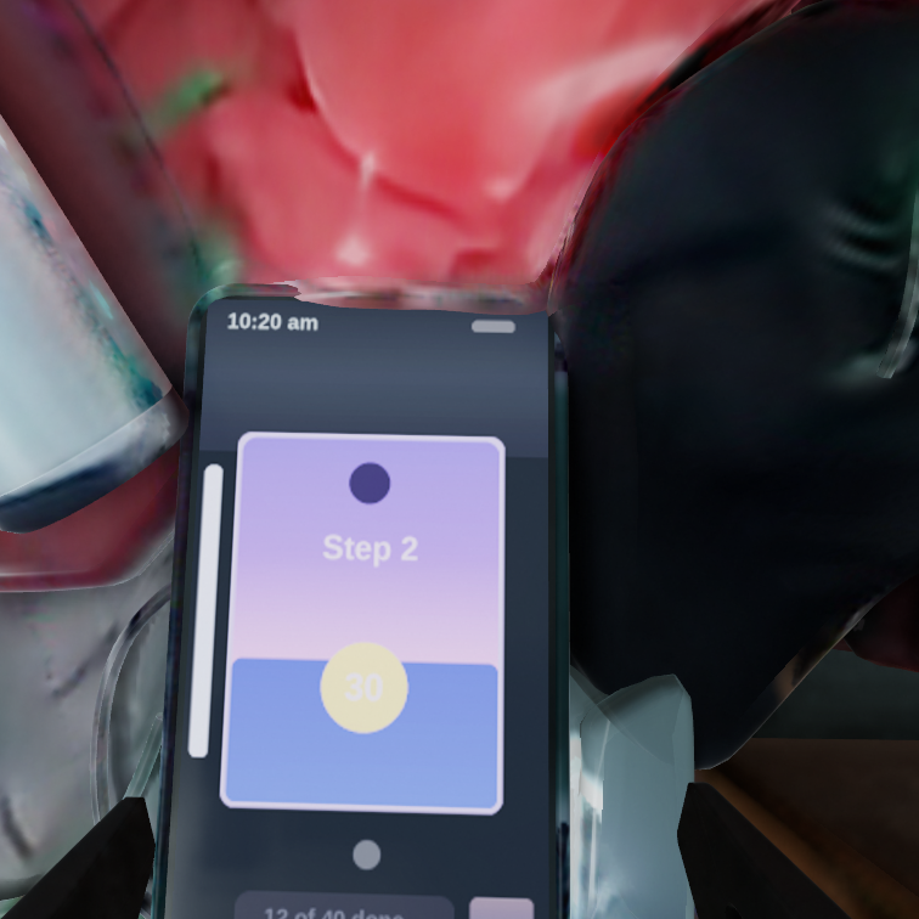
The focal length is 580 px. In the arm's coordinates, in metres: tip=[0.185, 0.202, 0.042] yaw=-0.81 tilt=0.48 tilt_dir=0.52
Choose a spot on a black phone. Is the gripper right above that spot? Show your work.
Black phone: at (388, 439)
Spot straight below the gripper: (405, 764)
Offset right in the image ≈ -0.004 m
Offset up in the image ≈ 0.063 m
Image right, in the arm's axes = (cos(yaw), sin(yaw)) = (cos(-0.81), sin(-0.81)) = (0.689, -0.724)
Image up, in the arm's axes = (-sin(yaw), cos(yaw)) = (0.724, 0.689)
Move = offset right × image right + offset up × image up = -0.004 × (0.689, -0.724) + 0.063 × (0.724, 0.689) = (0.043, 0.046) m
New position = tip + move = (0.185, 0.202) + (0.043, 0.046) = (0.228, 0.248) m
Distance to move = √(0.043² + 0.046²) = 0.063 m
Lined up (within 0.02 m)? 0.063 ≥ 0.02, so no
